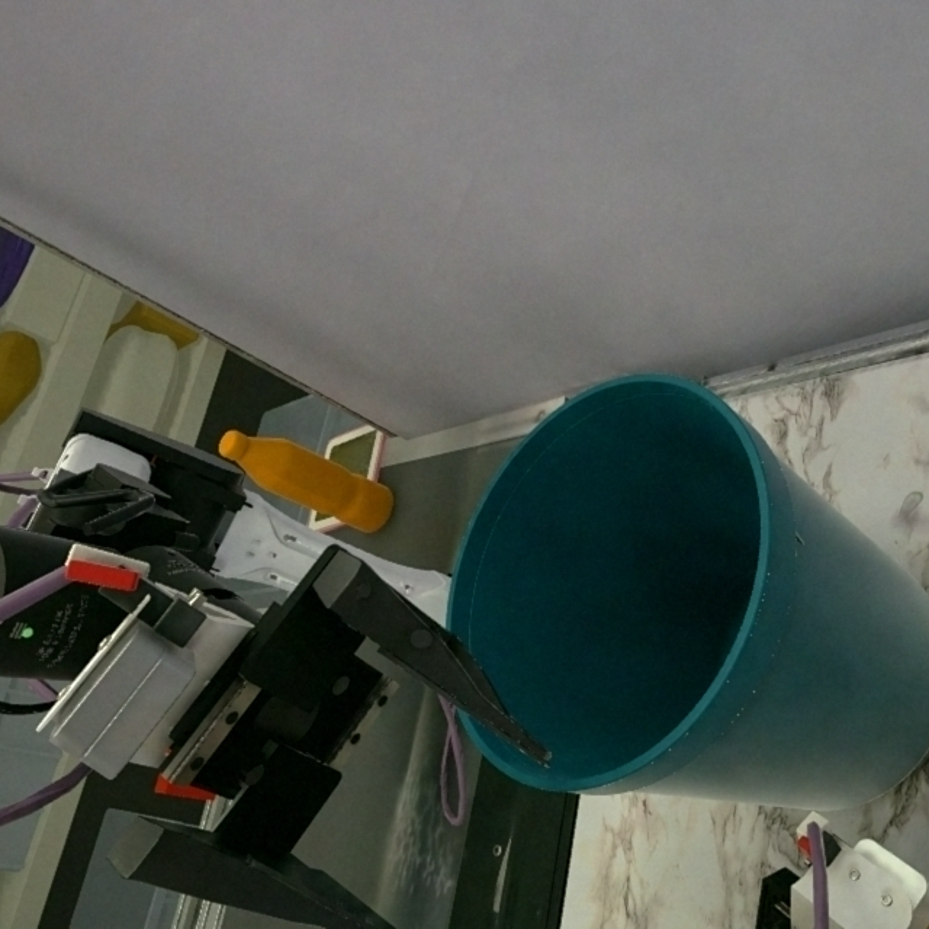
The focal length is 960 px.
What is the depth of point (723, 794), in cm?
55.8
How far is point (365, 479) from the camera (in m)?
1.203
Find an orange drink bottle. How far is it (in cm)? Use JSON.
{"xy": [349, 498], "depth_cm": 117.5}
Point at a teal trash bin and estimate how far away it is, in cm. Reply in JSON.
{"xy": [756, 633], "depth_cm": 45.7}
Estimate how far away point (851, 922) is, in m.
0.465
